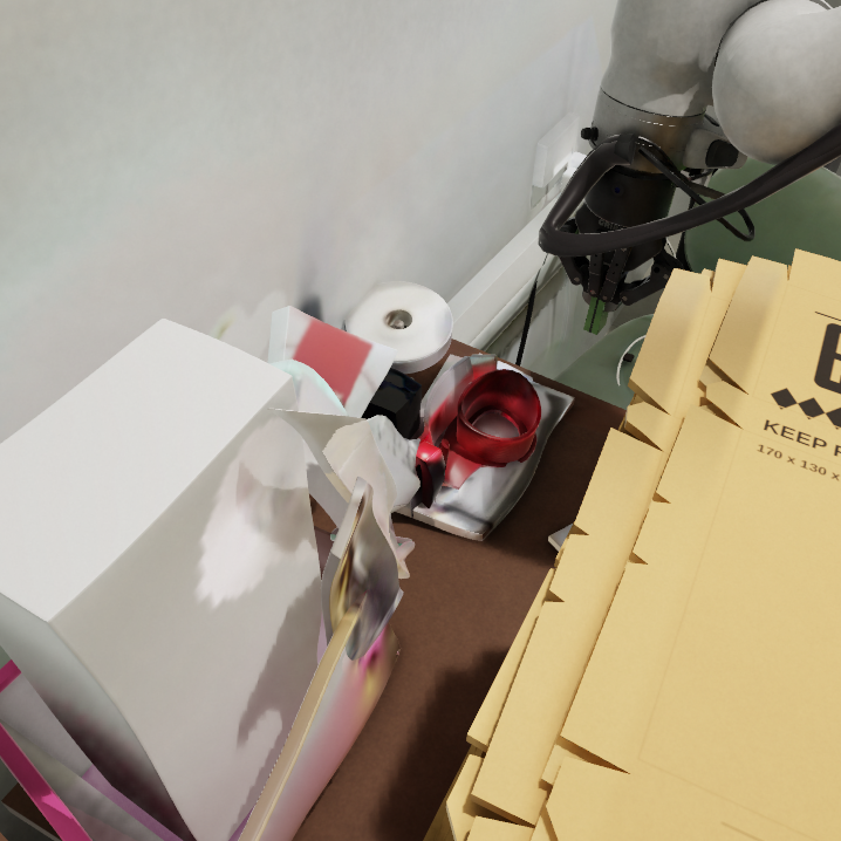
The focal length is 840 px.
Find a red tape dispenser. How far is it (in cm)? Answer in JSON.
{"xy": [477, 380], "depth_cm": 85.1}
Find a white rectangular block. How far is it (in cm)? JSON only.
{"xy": [130, 479], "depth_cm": 42.9}
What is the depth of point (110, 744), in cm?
50.7
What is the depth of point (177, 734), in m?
0.504
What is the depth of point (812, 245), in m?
1.362
